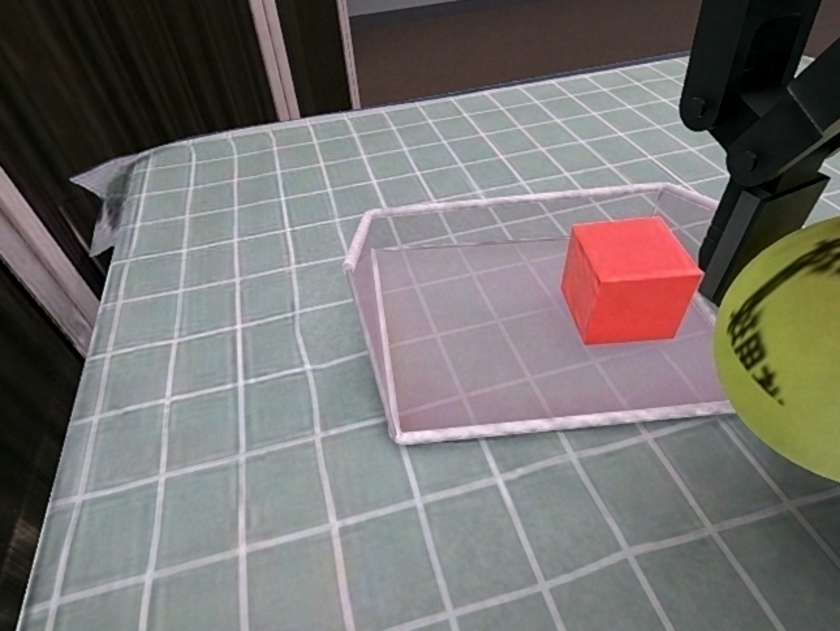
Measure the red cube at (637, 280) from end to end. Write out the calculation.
Physical size ~ 7.8 cm
Edges: (560, 288), (701, 274)
Size in the image = sqrt((701 - 560)**2 + (288 - 274)**2) = 142 px
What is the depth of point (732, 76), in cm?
12.0
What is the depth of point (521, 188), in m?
0.408
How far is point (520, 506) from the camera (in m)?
0.224
